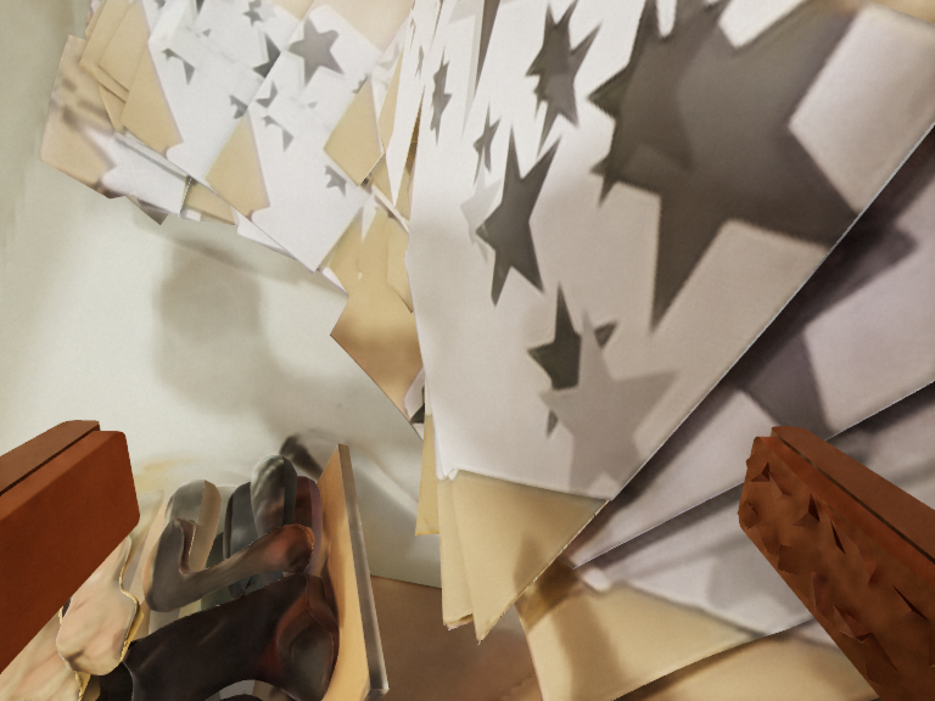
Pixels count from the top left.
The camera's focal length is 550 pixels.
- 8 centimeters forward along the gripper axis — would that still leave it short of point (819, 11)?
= No.
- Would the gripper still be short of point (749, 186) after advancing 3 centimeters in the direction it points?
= Yes.
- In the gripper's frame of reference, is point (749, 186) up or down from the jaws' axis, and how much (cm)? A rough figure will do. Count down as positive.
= -3
